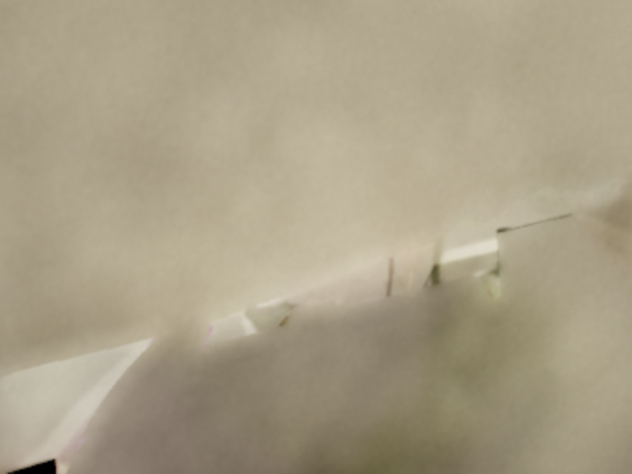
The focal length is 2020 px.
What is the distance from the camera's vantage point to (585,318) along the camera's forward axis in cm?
464.2

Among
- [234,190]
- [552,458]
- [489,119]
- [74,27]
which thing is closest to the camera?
[74,27]

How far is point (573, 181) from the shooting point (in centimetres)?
453.2

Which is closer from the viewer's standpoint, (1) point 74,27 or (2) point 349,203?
(1) point 74,27

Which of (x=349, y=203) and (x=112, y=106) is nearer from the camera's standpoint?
(x=112, y=106)

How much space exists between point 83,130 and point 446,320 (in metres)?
1.004

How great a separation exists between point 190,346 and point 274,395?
242 mm

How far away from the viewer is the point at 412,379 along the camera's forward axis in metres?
4.415

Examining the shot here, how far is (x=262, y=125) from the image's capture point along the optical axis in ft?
13.345

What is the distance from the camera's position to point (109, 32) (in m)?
3.840

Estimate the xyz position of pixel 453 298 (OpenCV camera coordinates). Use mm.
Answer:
(300, 135, 4425)

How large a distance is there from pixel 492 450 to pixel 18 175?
137.1 centimetres

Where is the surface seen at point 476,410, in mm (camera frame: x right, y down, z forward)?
(359, 388, 4531)

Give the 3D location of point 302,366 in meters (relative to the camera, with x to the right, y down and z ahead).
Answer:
(-0.029, 0.271, 4.251)

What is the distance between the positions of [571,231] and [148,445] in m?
1.115

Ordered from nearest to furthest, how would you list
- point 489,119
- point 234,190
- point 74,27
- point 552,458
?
1. point 74,27
2. point 234,190
3. point 489,119
4. point 552,458

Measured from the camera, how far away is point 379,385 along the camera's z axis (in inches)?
172.08

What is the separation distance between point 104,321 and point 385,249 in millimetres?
665

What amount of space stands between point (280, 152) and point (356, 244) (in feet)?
0.941

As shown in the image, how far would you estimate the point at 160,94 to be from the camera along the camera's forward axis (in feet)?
12.889

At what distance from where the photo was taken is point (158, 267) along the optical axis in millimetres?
4013

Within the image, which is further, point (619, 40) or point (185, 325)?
point (619, 40)

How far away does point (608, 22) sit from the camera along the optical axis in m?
4.482
